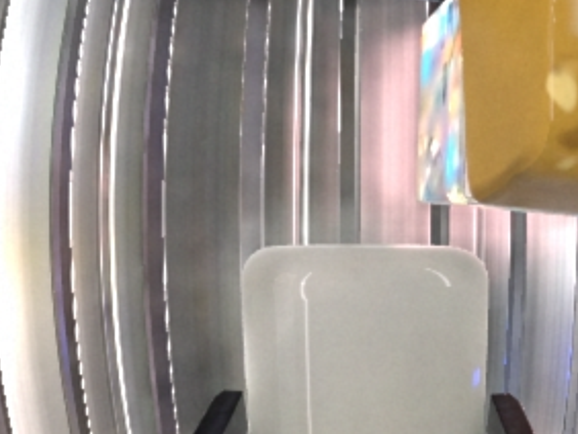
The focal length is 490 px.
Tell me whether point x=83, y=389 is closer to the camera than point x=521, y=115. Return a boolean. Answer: False
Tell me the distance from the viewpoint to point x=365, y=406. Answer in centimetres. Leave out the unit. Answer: 11.9
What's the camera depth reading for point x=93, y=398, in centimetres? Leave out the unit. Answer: 18.7
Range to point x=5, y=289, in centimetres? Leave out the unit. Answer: 18.5
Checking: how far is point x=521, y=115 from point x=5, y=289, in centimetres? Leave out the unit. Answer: 20.0
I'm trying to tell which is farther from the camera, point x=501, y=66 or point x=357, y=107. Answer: point x=357, y=107
